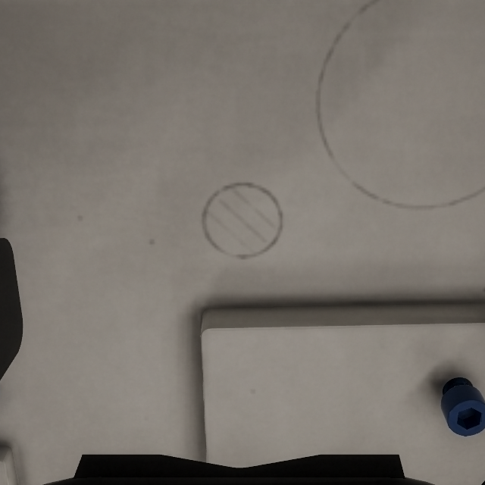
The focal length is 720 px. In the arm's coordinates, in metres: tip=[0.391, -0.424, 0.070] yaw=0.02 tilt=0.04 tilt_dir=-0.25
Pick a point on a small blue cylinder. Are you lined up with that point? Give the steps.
Small blue cylinder: at (471, 420)
Where the gripper would land: (251, 166)
Gap right in the image ≈ 0.062 m
Gap up in the image ≈ -0.068 m
Image right, in the arm's axes = (cos(yaw), sin(yaw)) = (cos(0.02), sin(0.02)) = (1.000, 0.020)
Image up, in the arm's axes = (-sin(yaw), cos(yaw)) = (-0.020, 1.000)
Move = gap right * image right + gap up * image up = 0.062 * (1.000, 0.020) + (-0.068) * (-0.020, 1.000) = (0.063, -0.067) m
New position = tip + move = (0.391, -0.424) + (0.063, -0.067) = (0.454, -0.491) m
Length of the move = sqrt(0.063^2 + (-0.067)^2) = 0.092 m
Lined up (within 0.02 m)? 0.092 >= 0.02, so no
